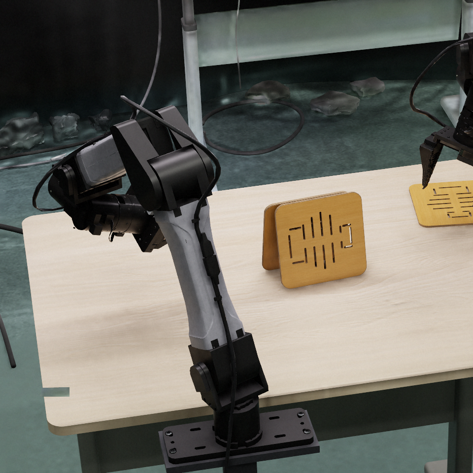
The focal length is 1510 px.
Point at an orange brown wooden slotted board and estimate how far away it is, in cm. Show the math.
Location: (341, 214)
Edge pixels: (277, 248), (364, 232)
Apparent size = sqrt((364 - 277)^2 + (248 - 232)^2) = 88 px
True size ≈ 14.1 cm
Distance from the camera = focal length * true size / apparent size = 1510 * 14.1 / 88 = 241.9 cm
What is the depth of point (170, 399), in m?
2.15
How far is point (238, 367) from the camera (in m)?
1.99
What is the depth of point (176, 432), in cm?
206.6
